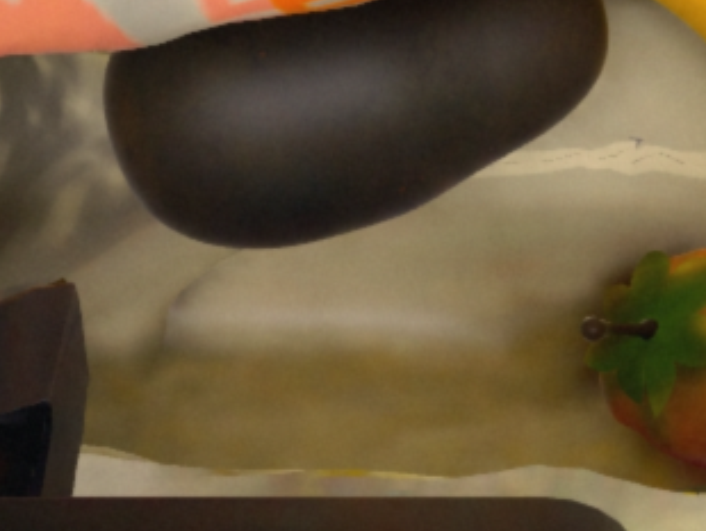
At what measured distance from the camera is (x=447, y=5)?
8.26 inches

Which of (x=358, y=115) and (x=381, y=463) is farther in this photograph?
(x=381, y=463)

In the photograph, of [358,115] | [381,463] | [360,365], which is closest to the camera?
[358,115]

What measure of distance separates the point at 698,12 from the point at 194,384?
15.3 centimetres

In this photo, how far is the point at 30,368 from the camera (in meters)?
0.126

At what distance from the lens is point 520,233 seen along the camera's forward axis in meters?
0.299

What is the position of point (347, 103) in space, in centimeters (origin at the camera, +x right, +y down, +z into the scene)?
(-0.1, -2.6, 20.6)

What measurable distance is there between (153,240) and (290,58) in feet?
0.313

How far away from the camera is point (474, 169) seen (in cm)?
22.6

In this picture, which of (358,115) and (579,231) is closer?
(358,115)

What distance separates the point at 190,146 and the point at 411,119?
0.036 m

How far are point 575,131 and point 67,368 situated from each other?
0.538ft

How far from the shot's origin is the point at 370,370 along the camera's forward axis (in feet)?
1.011

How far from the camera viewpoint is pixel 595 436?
0.936ft

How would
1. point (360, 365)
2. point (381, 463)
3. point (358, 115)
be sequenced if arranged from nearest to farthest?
1. point (358, 115)
2. point (381, 463)
3. point (360, 365)

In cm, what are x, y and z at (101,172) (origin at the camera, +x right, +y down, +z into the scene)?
(-5.3, -2.0, 27.1)

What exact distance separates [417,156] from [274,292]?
0.106 m

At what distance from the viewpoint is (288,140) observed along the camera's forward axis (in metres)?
0.207

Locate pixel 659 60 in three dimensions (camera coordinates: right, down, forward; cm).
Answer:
(6.3, -4.2, 26.1)

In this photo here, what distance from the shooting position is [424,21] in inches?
8.19

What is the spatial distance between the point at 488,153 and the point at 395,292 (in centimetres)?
9.1

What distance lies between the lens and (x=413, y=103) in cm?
20.8
